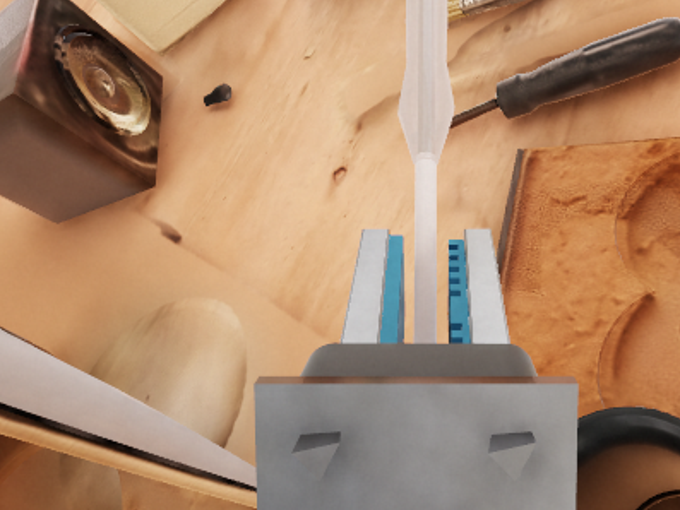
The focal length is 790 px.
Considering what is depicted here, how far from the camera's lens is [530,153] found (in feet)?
1.073

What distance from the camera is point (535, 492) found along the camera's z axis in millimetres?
67

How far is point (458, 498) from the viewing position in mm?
68

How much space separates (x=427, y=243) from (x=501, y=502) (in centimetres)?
10.6

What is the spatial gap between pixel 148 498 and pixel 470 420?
0.280 meters

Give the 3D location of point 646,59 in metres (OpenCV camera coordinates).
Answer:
(0.129, -0.082, 0.317)

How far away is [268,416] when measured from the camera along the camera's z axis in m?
0.068

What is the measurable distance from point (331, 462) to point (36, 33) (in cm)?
44.2

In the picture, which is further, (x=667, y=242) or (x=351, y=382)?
(x=667, y=242)

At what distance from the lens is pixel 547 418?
0.216ft

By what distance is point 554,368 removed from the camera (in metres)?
0.278

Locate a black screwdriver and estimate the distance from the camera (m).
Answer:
(550, 86), 0.337 m

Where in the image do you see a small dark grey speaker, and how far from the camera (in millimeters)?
(40, 124), 441 millimeters

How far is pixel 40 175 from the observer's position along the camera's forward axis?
0.483m

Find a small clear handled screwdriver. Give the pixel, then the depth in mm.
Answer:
[427, 11], 190 mm

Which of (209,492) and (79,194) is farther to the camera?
(79,194)

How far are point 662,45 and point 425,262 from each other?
203 millimetres

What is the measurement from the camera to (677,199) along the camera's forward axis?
11.13 inches

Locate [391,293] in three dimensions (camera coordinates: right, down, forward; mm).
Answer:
(10, 7, 151)

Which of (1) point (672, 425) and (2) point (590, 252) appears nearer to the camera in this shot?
(1) point (672, 425)
